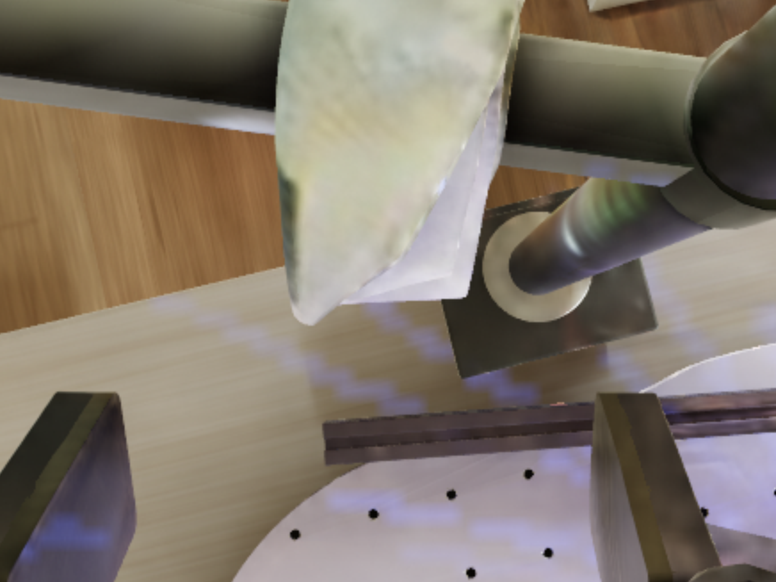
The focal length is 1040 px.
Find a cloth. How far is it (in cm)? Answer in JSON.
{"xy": [413, 25], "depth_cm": 16.7}
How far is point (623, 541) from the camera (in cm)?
11.0
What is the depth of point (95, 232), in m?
1.598
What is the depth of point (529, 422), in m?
0.494
